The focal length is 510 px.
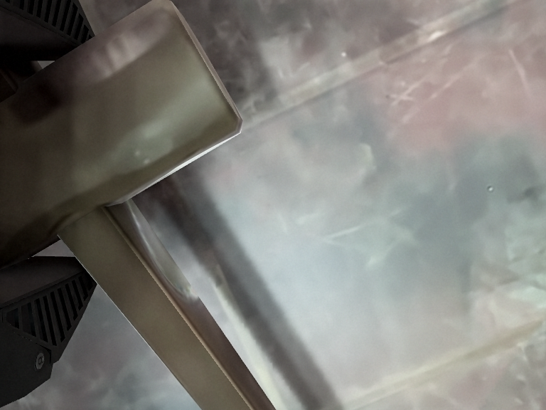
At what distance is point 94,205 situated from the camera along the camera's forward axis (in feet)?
0.555

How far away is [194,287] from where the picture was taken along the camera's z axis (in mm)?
260

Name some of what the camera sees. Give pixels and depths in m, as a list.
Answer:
- big hammer [68,187]: 0.162 m

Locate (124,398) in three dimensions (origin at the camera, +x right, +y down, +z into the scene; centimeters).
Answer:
(-7.7, 10.0, 26.6)

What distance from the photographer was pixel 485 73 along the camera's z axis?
24.5 centimetres

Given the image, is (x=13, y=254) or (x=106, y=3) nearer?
(x=13, y=254)

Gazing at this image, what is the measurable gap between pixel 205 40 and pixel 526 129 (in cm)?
16.1

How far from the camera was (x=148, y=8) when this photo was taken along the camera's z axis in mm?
161

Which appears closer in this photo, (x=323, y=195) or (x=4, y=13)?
(x=4, y=13)

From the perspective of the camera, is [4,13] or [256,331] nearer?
[4,13]

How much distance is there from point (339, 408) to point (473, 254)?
0.102 metres

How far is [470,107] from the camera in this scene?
247 mm

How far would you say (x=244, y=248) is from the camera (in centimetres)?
25.7

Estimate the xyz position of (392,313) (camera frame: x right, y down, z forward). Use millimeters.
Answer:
(59, 54, 255)

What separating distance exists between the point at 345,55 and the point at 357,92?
1.9cm

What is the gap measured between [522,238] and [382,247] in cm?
6.7

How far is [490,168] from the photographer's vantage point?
0.248m

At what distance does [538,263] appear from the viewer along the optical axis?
249 mm
